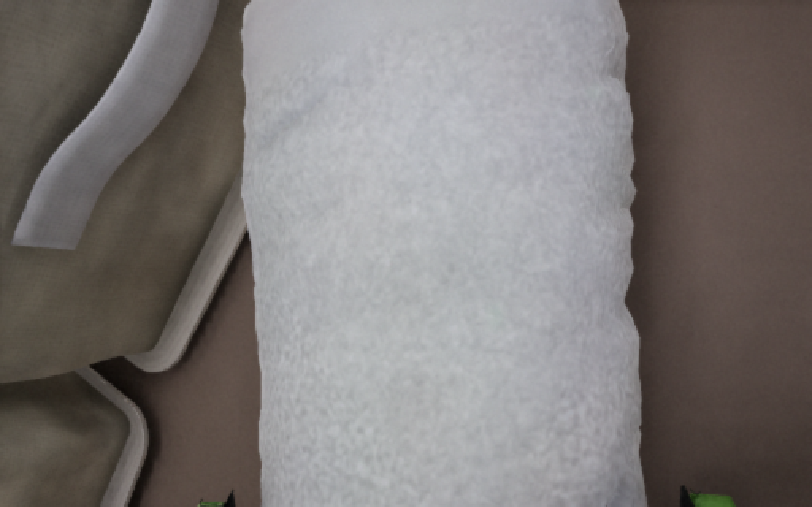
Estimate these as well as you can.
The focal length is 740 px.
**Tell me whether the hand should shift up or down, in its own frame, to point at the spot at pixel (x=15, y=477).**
down

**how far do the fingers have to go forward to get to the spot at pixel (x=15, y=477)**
0.043 meters

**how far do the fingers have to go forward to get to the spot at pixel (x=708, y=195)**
0.047 meters

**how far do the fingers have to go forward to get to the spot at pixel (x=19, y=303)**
0.038 meters

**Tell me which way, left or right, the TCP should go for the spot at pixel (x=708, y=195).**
right

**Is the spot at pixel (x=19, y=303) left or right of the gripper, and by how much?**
0.111 meters to the left

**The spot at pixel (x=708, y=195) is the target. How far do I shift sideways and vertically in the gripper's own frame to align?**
0.061 meters to the right, 0.055 meters up

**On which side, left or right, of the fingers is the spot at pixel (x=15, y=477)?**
left

